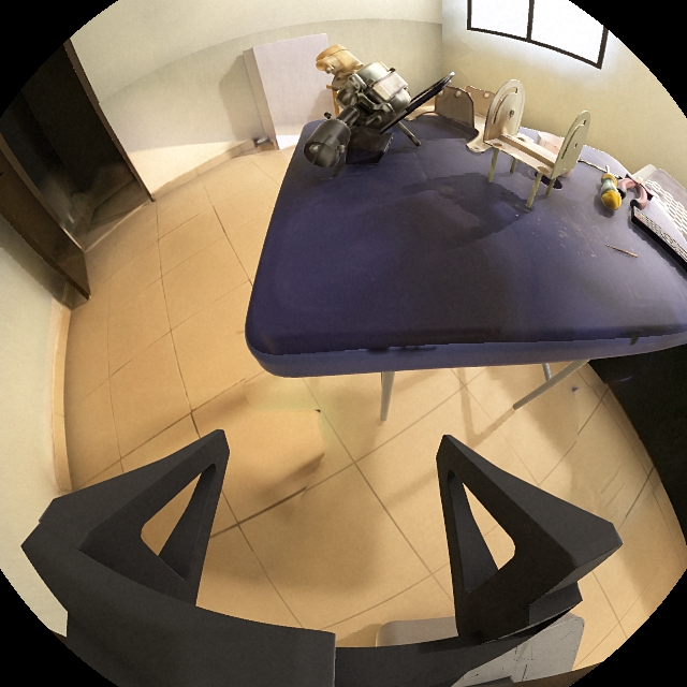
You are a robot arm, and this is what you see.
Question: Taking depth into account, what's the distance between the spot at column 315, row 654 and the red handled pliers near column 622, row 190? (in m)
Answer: 0.516

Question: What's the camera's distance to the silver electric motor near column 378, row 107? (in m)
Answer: 0.218

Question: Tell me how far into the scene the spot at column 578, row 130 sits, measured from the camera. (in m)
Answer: 0.134

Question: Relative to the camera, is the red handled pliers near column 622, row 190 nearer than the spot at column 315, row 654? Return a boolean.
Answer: false

